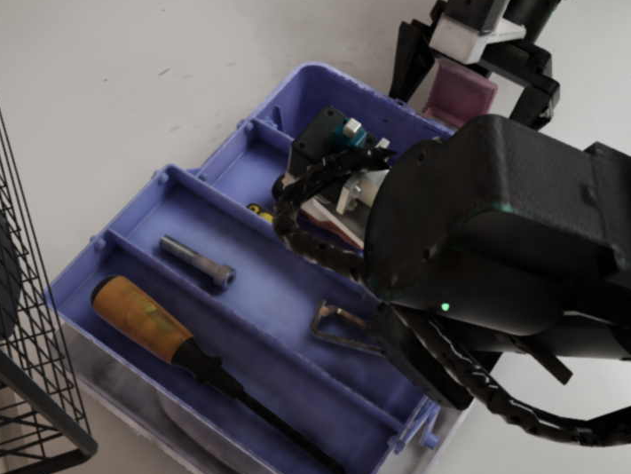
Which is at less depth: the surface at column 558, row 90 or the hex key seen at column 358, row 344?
the hex key seen at column 358, row 344
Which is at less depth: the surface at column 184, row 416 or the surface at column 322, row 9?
the surface at column 184, row 416
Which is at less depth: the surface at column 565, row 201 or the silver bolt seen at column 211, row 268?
the surface at column 565, row 201
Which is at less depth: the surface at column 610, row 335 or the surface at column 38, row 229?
the surface at column 610, row 335
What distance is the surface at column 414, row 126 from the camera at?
58.2 cm
